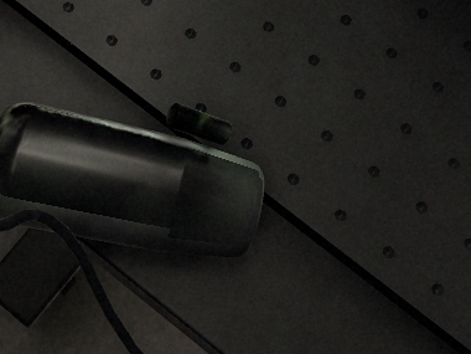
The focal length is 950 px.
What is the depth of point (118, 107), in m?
0.433
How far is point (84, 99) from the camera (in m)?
0.433
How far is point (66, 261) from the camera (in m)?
1.061
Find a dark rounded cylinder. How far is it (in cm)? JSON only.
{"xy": [35, 152], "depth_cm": 37.2}
